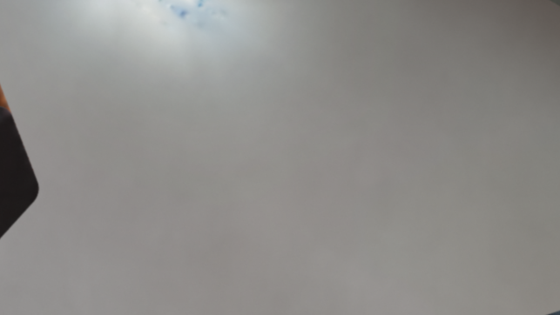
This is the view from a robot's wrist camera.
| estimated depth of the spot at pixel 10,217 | 10.6 cm |
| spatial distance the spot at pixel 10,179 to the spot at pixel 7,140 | 0.7 cm |
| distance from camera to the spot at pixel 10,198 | 10.5 cm |
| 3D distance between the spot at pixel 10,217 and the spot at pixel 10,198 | 0.4 cm |
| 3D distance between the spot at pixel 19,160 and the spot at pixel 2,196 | 0.7 cm |
